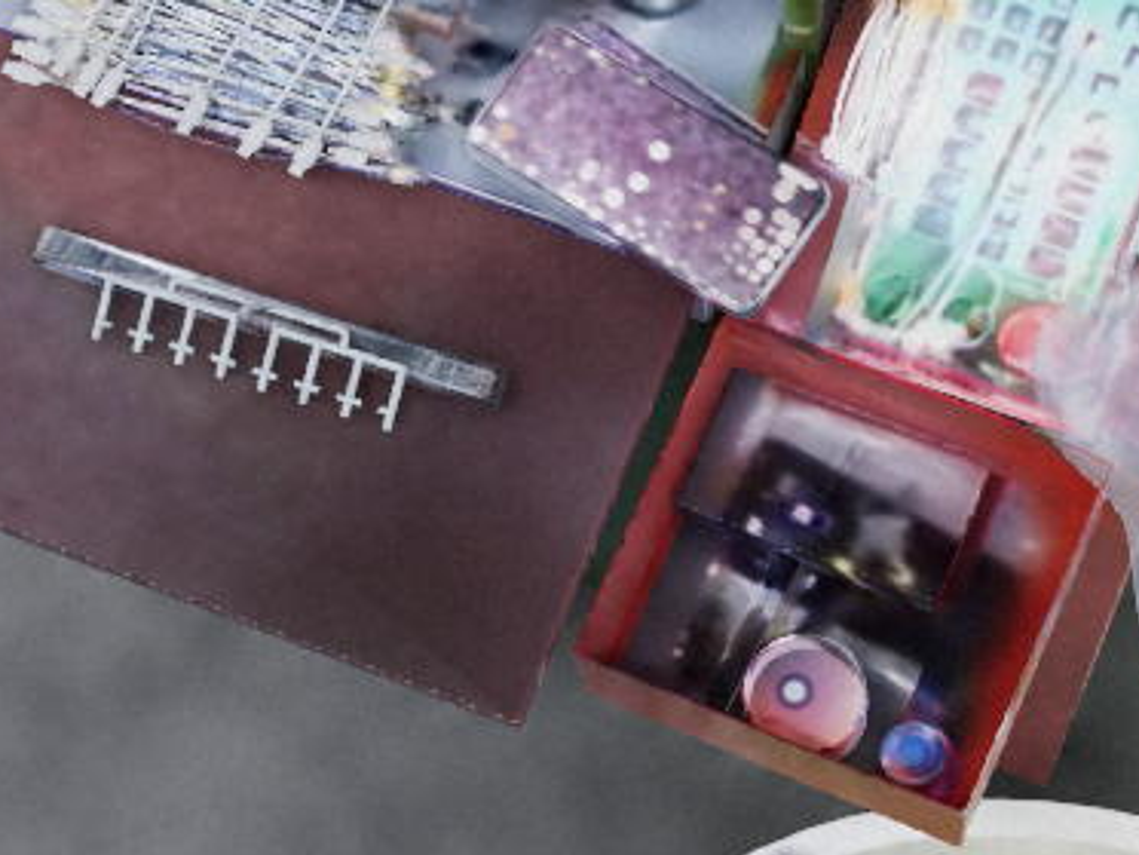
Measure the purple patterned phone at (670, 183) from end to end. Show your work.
Physical size ≈ 16.6 cm
Edges: (502, 80), (792, 258)
Apparent size = √((792 - 502)² + (258 - 80)²) = 340 px
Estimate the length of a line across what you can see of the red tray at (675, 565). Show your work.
Physical size ≈ 21.4 cm
Edges: (643, 491), (1040, 657)
Apparent size = √((1040 - 643)² + (657 - 491)²) = 430 px
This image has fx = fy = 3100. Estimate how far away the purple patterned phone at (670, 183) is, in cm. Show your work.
Distance = focal length × physical size / apparent size = 3100 × 16.6 / 340 = 151.4 cm
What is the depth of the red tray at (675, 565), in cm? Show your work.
Distance = focal length × physical size / apparent size = 3100 × 21.4 / 430 = 154.3 cm
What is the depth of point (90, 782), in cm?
224.0
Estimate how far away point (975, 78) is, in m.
1.475
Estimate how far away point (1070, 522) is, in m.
1.545
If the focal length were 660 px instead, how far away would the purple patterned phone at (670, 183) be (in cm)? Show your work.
Distance = focal length × physical size / apparent size = 660 × 16.6 / 340 = 32.2 cm
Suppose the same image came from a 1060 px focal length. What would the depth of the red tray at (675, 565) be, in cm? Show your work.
Distance = focal length × physical size / apparent size = 1060 × 21.4 / 430 = 52.8 cm
